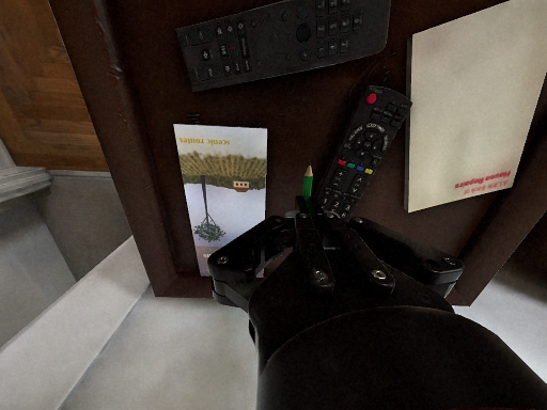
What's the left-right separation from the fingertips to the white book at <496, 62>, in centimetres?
right: 18.0 centimetres

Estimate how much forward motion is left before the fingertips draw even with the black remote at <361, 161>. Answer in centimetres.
around 3.7 centimetres

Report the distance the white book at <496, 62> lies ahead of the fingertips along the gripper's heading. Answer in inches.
around 2.0 inches

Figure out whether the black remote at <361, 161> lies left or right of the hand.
right

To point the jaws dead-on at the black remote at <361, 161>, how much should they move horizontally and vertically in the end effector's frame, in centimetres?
right: 6.6 centimetres; up: 3.3 centimetres

